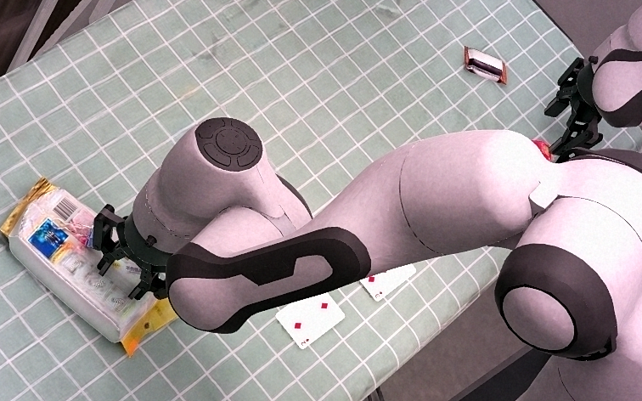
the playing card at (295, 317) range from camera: 1.95 m.
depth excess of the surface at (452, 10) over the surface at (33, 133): 0.42 m.
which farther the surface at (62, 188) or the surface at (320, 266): The surface at (62, 188).
